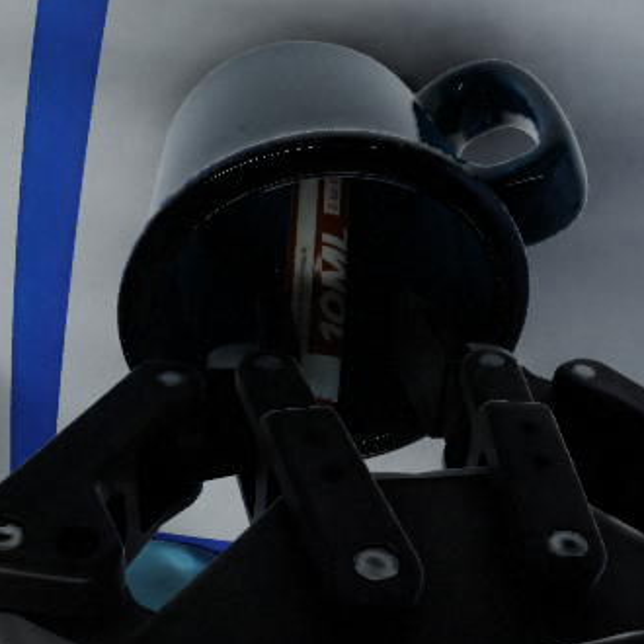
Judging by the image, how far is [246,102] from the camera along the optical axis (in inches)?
6.60

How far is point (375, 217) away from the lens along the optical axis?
24.3 cm

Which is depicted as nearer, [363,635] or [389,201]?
[363,635]

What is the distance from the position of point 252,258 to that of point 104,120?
2.89 inches

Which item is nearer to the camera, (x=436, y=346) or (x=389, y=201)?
(x=436, y=346)

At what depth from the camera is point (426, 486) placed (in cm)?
10.2

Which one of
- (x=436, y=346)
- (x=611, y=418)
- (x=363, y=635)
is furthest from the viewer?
(x=436, y=346)

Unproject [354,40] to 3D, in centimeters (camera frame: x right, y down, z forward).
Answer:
(1.2, -9.2, 21.0)

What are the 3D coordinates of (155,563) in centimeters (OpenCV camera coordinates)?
(-8.8, 13.6, 35.6)

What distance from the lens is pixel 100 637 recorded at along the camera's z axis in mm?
78

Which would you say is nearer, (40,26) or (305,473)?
(305,473)

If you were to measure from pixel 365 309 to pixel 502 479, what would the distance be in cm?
14.0

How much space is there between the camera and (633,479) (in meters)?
0.120

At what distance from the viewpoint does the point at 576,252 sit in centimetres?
27.7

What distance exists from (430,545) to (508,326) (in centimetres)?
9.3

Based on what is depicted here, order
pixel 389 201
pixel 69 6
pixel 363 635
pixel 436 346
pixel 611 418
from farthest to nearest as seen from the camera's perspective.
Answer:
1. pixel 389 201
2. pixel 69 6
3. pixel 436 346
4. pixel 611 418
5. pixel 363 635

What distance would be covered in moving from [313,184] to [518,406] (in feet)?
0.335

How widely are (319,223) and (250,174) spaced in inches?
2.12

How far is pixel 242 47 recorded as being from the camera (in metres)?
0.208

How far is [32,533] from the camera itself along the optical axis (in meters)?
0.081

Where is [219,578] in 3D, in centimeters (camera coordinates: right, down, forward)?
(-1.2, 3.3, 8.2)

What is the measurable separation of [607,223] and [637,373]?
10.2 centimetres

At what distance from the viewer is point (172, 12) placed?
0.197m
